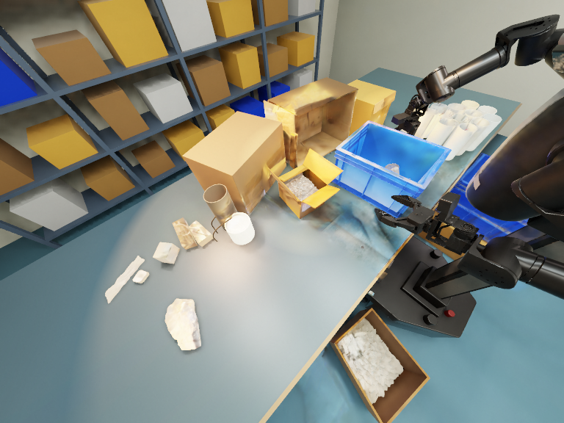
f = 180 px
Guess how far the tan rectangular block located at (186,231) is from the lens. About 86.3 cm
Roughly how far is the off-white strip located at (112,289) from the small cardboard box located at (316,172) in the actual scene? About 100.0 cm
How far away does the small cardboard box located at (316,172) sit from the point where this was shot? About 87.4 cm
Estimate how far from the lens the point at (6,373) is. About 62.7 cm
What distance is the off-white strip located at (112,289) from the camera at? About 75.1 cm
